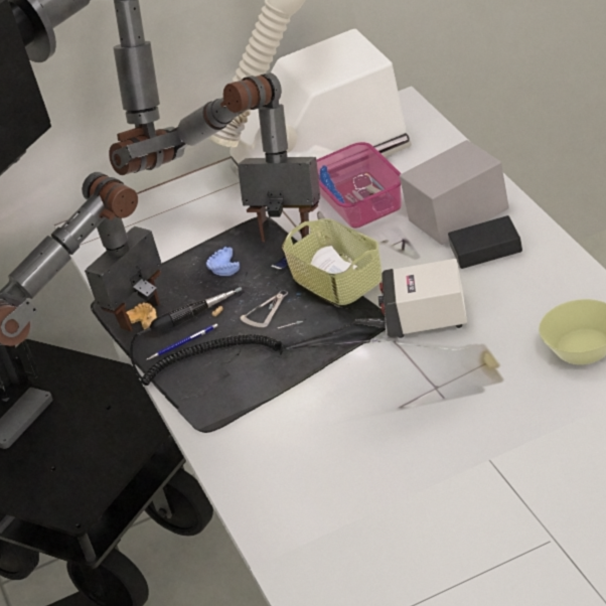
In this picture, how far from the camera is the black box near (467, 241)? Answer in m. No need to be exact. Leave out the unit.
3.2
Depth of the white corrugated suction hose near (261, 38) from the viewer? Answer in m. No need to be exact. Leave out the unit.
3.4
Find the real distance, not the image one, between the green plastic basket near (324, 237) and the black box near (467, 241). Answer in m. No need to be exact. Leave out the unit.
0.3
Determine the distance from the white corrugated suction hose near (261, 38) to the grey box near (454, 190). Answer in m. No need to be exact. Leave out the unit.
0.5
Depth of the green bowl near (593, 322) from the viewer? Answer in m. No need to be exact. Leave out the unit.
3.0
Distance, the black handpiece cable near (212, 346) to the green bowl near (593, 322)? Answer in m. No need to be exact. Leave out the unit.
0.7
